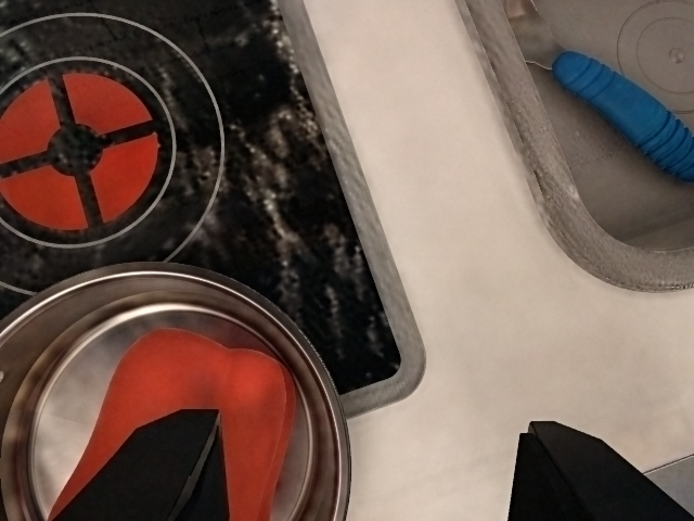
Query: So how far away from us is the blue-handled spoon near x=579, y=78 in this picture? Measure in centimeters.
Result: 24.0 centimeters
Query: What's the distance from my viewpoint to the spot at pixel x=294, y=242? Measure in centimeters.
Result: 16.5 centimeters
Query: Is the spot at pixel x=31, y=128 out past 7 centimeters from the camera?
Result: yes
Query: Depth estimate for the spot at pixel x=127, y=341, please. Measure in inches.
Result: 6.2 inches
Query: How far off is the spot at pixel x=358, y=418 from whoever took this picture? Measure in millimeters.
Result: 162 millimeters
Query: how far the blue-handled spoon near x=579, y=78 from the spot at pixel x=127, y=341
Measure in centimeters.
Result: 21.4 centimeters
